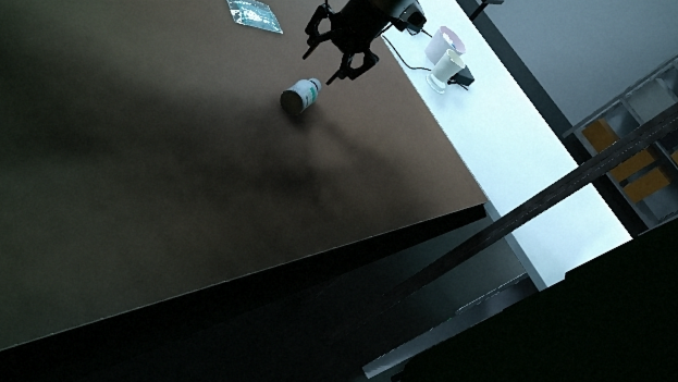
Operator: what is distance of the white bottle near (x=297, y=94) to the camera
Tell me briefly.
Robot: Depth: 0.908 metres.
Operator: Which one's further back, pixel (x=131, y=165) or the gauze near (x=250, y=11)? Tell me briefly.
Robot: The gauze near (x=250, y=11) is deeper.
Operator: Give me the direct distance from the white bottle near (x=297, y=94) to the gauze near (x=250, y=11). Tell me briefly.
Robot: Estimated: 0.257 metres.
